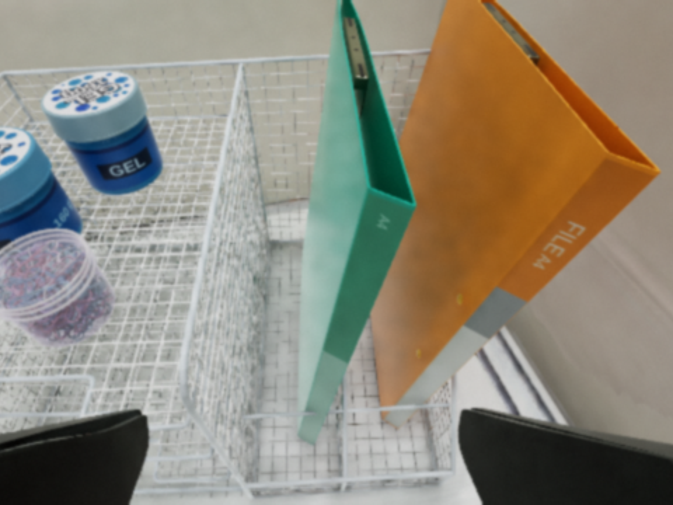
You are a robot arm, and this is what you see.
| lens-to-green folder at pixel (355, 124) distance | 166 millimeters |
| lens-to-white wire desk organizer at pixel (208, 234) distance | 197 millimeters |
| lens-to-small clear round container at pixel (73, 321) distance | 193 millimeters |
